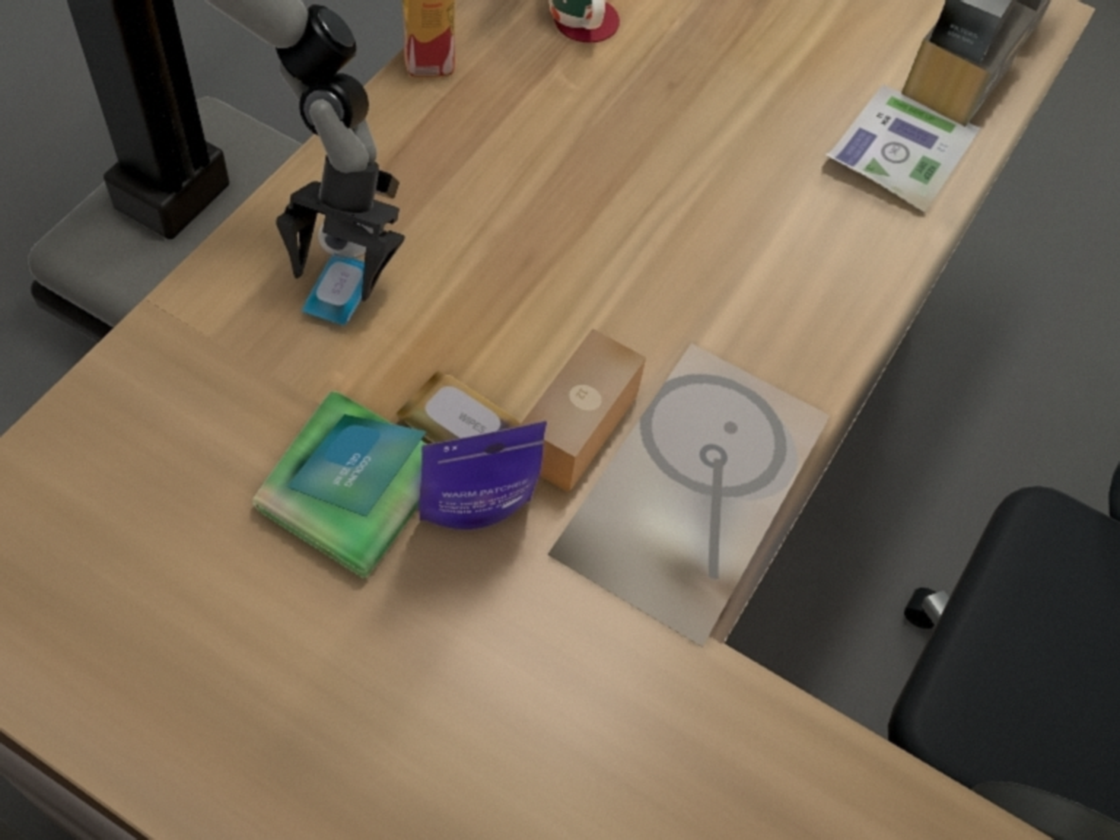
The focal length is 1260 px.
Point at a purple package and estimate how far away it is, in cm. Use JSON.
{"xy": [473, 481], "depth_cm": 120.4}
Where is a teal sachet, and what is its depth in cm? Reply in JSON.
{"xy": [343, 476], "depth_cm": 126.7}
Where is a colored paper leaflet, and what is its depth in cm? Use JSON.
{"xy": [888, 139], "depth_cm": 161.2}
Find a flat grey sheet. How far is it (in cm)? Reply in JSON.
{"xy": [691, 554], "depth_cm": 128.2}
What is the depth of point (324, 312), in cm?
139.3
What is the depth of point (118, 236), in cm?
209.0
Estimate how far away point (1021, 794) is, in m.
1.34
